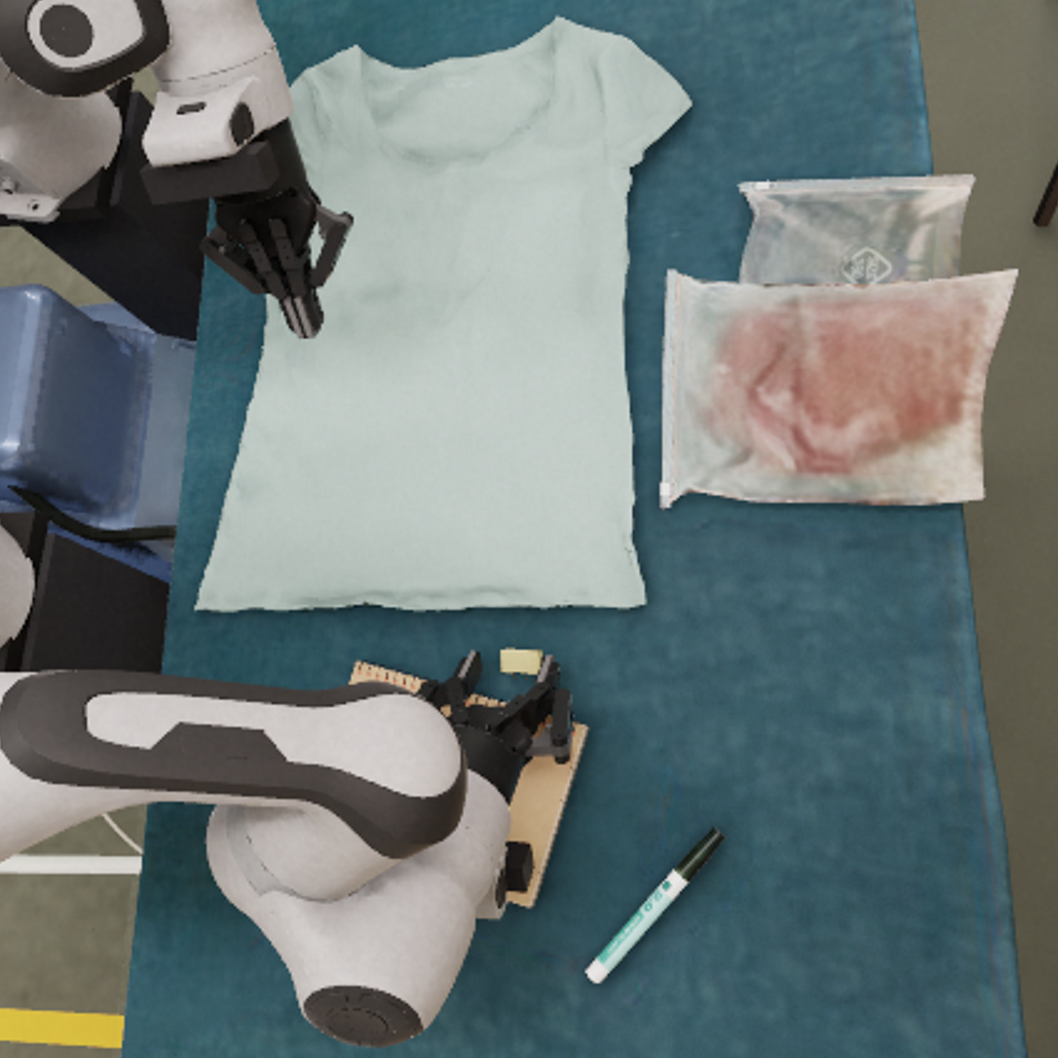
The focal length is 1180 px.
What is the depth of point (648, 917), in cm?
88.5
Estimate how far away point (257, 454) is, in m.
1.096
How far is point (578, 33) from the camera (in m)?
1.124
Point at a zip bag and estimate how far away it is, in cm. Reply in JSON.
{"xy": [880, 382], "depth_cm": 90.8}
